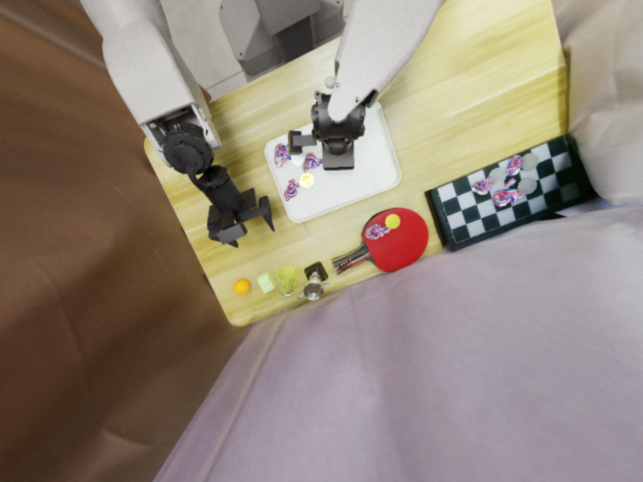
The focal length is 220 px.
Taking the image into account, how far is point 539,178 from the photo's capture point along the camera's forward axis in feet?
1.70

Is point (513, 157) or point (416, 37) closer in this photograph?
point (416, 37)

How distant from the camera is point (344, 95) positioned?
0.27m

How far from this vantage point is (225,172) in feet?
1.26

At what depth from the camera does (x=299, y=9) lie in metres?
0.58

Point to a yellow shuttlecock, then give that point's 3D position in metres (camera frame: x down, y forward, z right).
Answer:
[291, 277], at (0.104, 0.631, -0.088)

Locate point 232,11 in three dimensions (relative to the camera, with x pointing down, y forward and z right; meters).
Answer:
(-0.891, 0.828, -0.348)

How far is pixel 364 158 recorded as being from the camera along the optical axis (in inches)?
22.22

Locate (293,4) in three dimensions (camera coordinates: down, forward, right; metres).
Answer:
(-0.619, 0.561, -0.074)

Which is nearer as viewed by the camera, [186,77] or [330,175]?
[186,77]

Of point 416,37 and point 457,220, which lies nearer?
point 416,37

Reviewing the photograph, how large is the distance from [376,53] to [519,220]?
0.53 meters

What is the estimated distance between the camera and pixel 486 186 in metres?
0.50

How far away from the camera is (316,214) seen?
58.9cm

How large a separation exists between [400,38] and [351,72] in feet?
0.21

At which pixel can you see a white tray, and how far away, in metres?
[364,180], 0.574 metres

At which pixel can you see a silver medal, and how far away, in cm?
(493, 175), 51.6 cm

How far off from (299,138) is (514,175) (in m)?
0.51

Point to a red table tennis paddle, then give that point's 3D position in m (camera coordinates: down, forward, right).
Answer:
(396,257), at (0.044, 0.595, 0.204)

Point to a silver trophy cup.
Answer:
(315, 277)

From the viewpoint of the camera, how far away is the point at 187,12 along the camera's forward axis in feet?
3.89

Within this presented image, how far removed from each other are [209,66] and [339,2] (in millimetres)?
824
